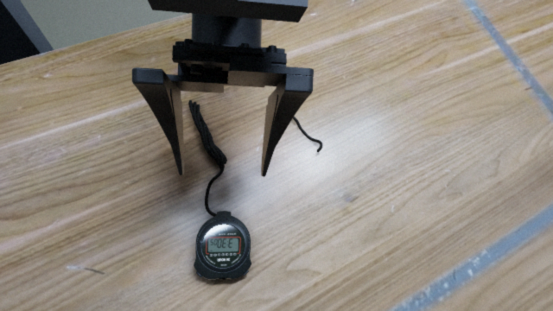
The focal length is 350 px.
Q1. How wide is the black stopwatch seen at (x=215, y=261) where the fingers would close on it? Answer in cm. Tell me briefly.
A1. The black stopwatch seen at (x=215, y=261): about 5.8 centimetres.

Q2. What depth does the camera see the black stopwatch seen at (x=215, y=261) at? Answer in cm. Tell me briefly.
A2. 36.1 centimetres or so.

